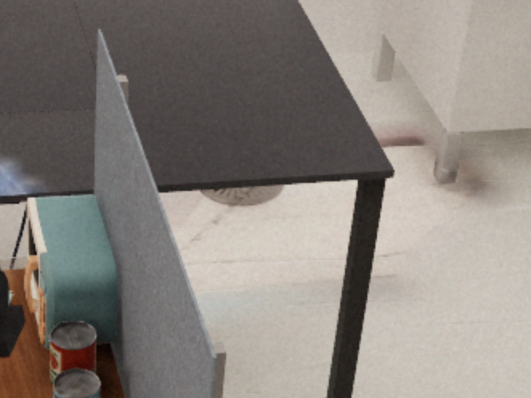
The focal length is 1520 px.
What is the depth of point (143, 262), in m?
2.038
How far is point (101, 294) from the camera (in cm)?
223.4
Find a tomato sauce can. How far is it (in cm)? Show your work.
Position in the image: (74, 336)
Edges: (49, 352), (95, 350)
Apparent size = √((95 - 49)² + (352 - 350)²) = 46 px
Physical size ≈ 6.6 cm
Distance = focal length · physical size / apparent size = 1520 · 6.6 / 46 = 218.1 cm
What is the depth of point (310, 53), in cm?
303.6
